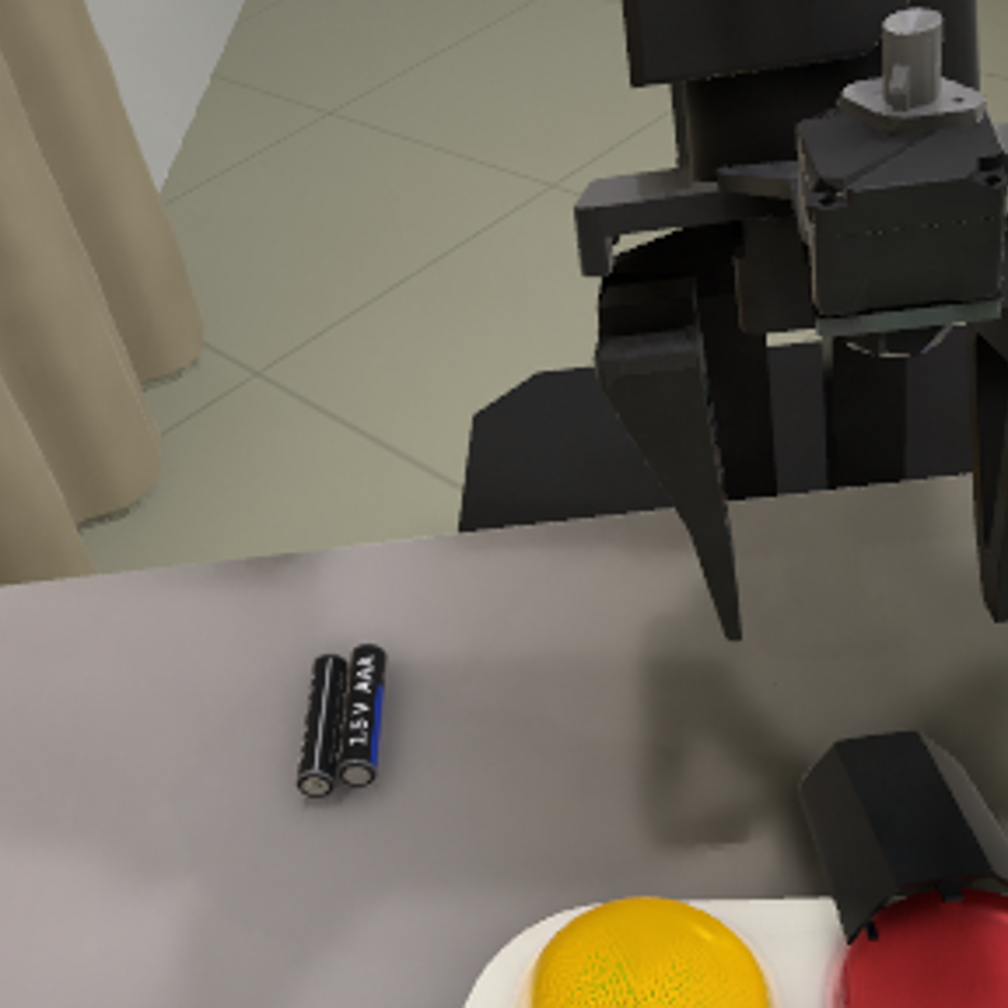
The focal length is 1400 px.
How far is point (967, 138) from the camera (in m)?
0.19
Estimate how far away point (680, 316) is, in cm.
28.6
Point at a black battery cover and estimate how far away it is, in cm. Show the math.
Location: (901, 796)
Edge pixels: (823, 869), (992, 815)
Apparent size = sqrt((992 - 823)**2 + (869 - 815)**2) = 177 px
Real size ~ 3.8 cm
Distance = focal length * real size / apparent size = 1400 * 3.8 / 177 = 30.1 cm
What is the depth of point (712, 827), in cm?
33.7
